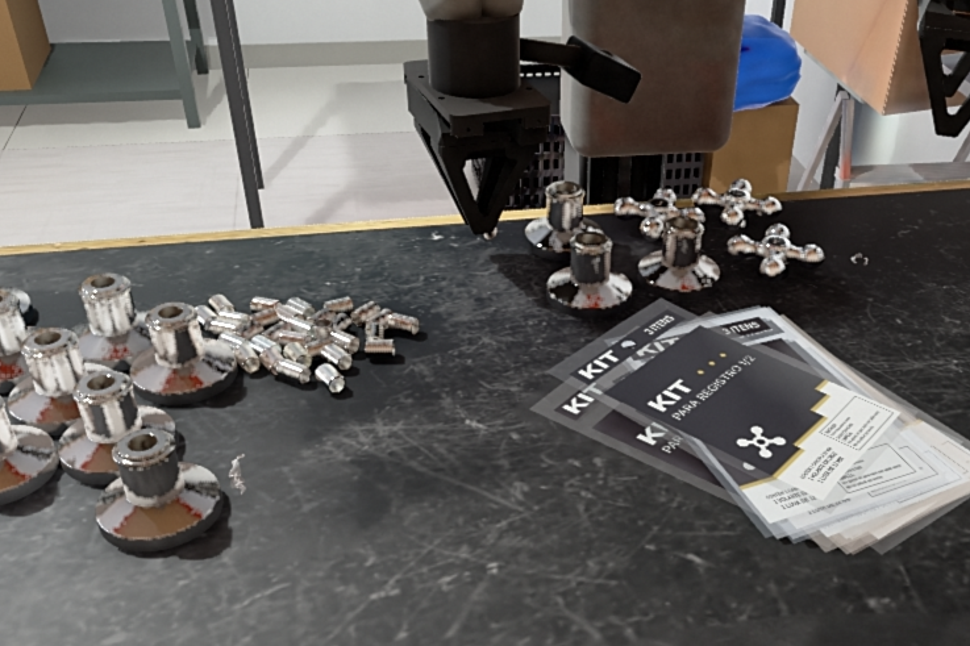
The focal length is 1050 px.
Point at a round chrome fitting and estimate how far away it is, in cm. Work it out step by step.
Position in the image: (567, 213)
Edges: (529, 249), (582, 202)
Size in pixels = sqrt((582 - 529)**2 + (249 - 202)**2) = 71 px
Physical size ~ 5.1 cm
Depth = focal length * physical size / size in pixels = 1050 * 5.1 / 71 = 75.4 cm
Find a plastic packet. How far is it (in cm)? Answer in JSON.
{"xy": [689, 358], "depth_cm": 62.6}
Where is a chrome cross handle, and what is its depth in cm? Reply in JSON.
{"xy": [773, 266], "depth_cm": 70.3}
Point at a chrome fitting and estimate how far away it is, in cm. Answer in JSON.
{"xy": [15, 455], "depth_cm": 51.9}
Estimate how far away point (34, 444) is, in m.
0.530
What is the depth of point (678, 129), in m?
1.057
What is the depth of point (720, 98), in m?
1.048
